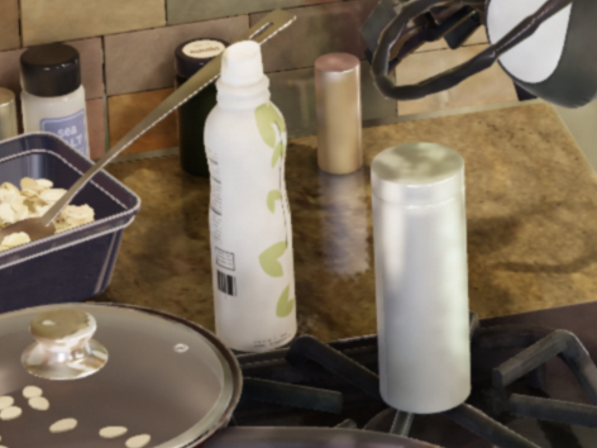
the light tan cylinder at (338, 106) range from camera:
9ft
the long metal utensil at (182, 93) range from camera:
8ft
point (481, 130) range from camera:
9ft
point (344, 218) range from camera:
9ft
